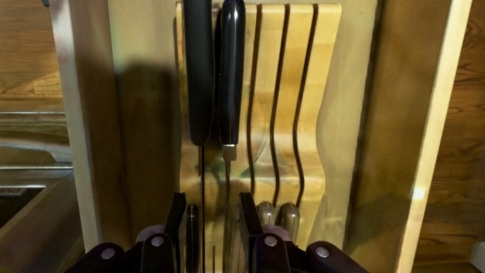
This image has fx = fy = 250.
What is the depth gap between the gripper fingertips and the kitchen knife at 229,139, along the approach direction only? No need to be exact.
Answer:
7 cm.
How far are the pincers' tips from the knife at 195,15? No need to be exact.
Answer:
13 cm.
how far ahead of the gripper tips is point 251,133 along its axis
No need to be exact.
Answer:
11 cm.
Should you shift left or right to be lined up with the kitchen knife at 229,139?
Answer:
Right.
How far to the side of the end effector does point 251,133 lie? No need to be exact.
Answer:
Right: 4 cm.
How far away is point 265,113 from the hand's fingertips? No need to be exact.
Answer:
12 cm.
